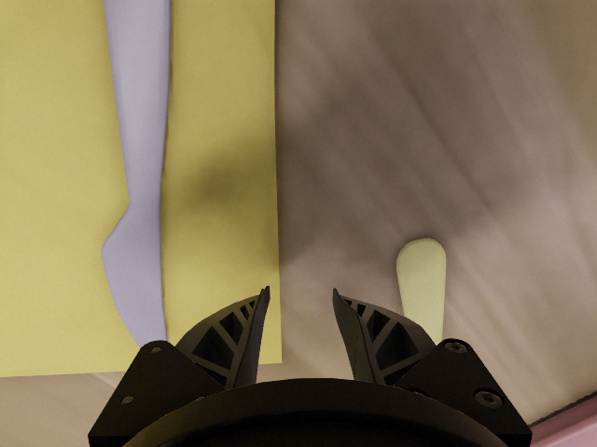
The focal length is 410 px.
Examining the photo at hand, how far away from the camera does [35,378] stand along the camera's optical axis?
0.701 feet

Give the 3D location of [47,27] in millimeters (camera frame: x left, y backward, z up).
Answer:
(78, -128, 61)

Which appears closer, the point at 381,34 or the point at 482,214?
the point at 381,34

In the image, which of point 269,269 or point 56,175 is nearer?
point 56,175

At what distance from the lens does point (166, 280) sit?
0.182m

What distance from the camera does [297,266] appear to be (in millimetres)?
185

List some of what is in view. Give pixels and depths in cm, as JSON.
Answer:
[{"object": "light purple plastic knife", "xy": [123, 252], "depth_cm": 16.9}]

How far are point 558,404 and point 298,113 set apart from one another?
24.3 cm

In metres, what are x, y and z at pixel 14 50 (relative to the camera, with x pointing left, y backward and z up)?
(0.090, -0.131, 0.055)

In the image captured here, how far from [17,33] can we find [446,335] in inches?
8.67

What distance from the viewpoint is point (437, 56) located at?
141 mm

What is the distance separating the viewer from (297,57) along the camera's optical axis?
0.139 meters

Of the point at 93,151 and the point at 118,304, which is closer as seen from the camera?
the point at 93,151

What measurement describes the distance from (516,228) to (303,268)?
95 mm

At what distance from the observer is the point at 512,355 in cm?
22.5

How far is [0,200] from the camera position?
0.158 meters

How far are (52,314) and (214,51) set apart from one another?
0.141 meters

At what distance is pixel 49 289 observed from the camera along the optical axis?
0.594 ft
